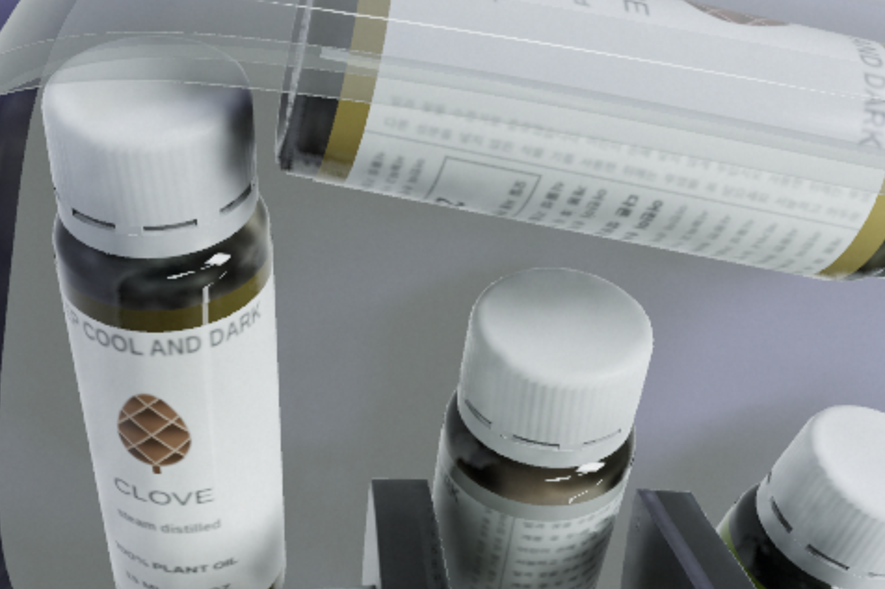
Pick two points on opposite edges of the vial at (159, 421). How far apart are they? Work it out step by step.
True size ≈ 2.3 cm
Edges: (85, 428), (278, 410)
Size in pixels = √((278 − 85)² + (428 − 410)²) = 194 px
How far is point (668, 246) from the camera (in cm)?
13.7
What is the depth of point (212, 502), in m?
0.163
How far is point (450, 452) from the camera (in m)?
0.166
